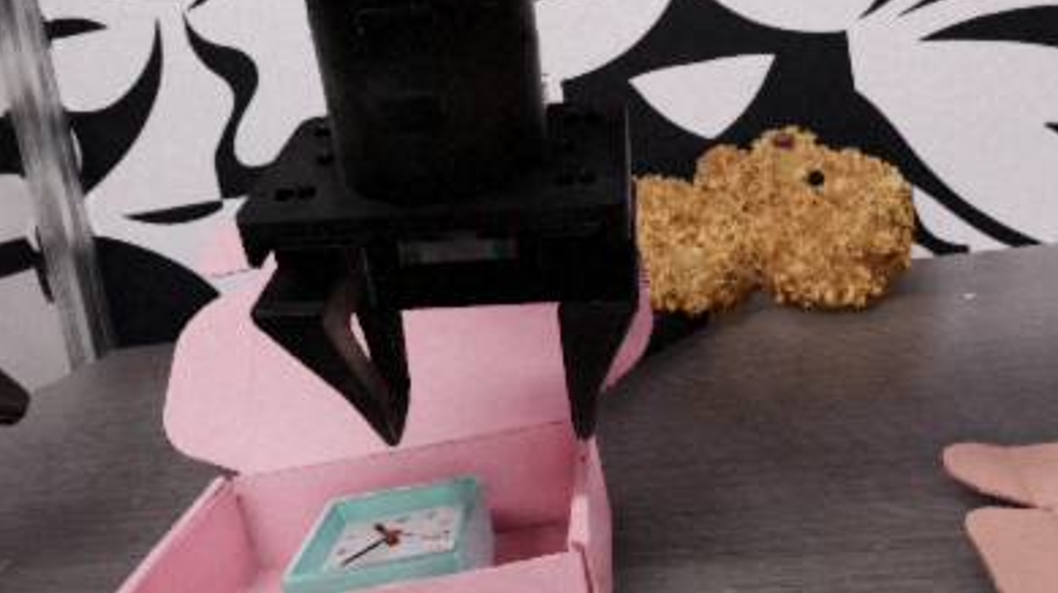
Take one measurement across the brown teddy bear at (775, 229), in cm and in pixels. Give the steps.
Actual size ~ 11.6 cm
Opposite edges: (769, 131), (780, 301)
Size in pixels = sqrt((780 - 769)**2 + (301 - 131)**2) = 170 px
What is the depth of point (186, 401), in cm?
40.5
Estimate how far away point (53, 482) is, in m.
0.533
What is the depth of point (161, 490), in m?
0.492
